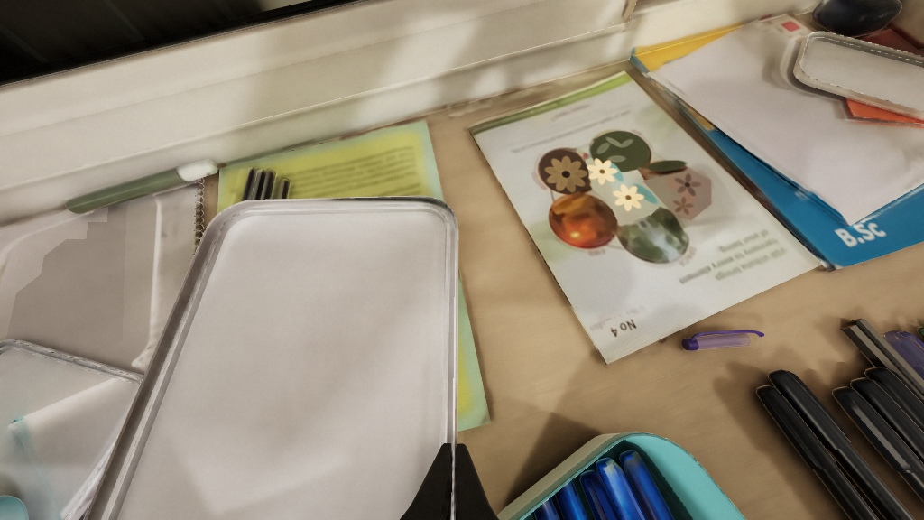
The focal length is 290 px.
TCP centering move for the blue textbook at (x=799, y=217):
right by 267mm and up by 76mm
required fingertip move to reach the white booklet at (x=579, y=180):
right by 107mm, up by 106mm and forward by 182mm
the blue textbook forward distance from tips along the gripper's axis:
145mm
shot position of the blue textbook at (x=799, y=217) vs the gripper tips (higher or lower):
higher
